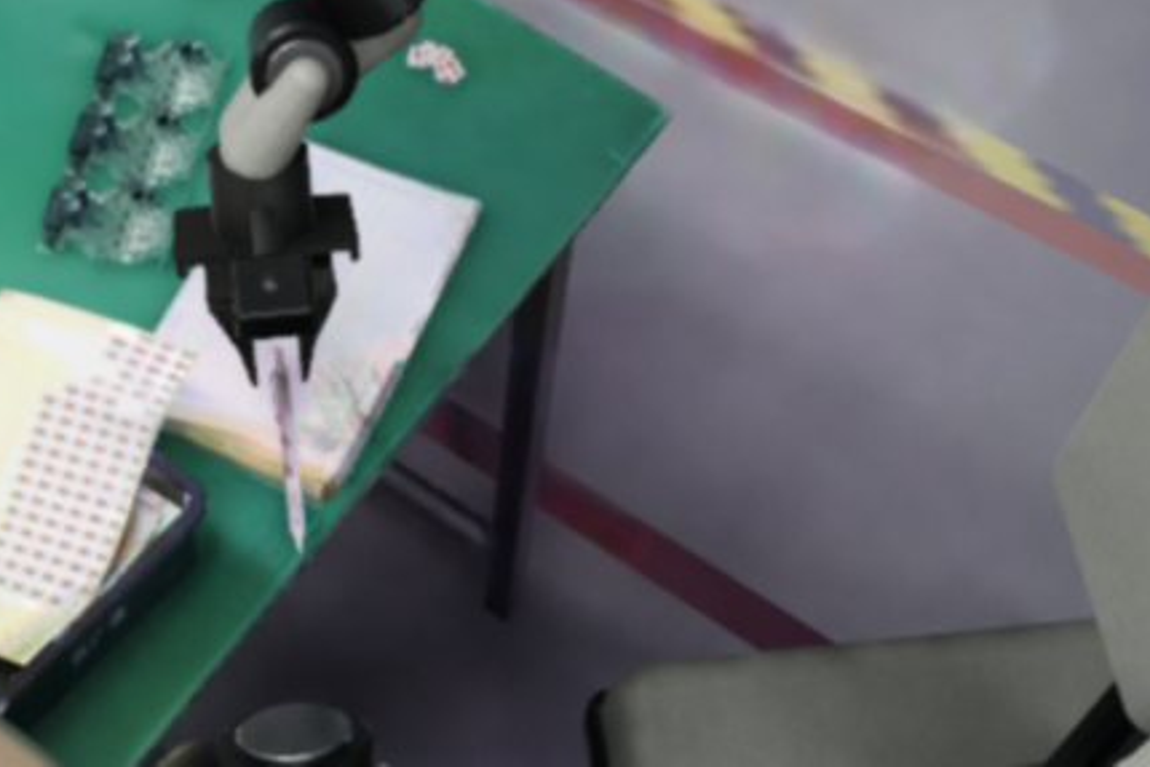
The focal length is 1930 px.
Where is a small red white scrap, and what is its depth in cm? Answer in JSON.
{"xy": [434, 54], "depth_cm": 130.5}
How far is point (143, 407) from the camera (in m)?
1.066
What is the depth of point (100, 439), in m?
1.062
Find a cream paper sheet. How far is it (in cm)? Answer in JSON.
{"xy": [60, 415], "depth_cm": 107.0}
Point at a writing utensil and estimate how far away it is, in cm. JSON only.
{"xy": [282, 420], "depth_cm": 113.4}
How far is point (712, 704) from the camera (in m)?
1.636
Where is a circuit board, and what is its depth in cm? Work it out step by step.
Pixel: (161, 156)
Endpoints: (75, 131), (194, 170)
Size in the image = √((194 - 75)² + (170 - 131)²) = 125 px
Actual size ≈ 8.2 cm
Depth = focal length · actual size / size in the image = 1930 · 8.2 / 125 = 126.6 cm
